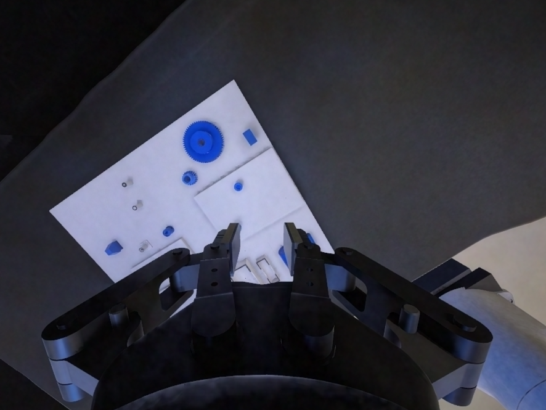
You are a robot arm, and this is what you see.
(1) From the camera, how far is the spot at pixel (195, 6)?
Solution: It's about 27.8 cm away.
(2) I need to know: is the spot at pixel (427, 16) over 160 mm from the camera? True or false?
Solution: true
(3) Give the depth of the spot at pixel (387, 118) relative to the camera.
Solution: 33.9 cm.
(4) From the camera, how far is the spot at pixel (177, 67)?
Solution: Close to 29.6 cm.
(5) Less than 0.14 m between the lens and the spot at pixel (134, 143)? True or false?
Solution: false
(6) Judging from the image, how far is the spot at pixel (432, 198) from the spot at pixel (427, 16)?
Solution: 26.8 cm
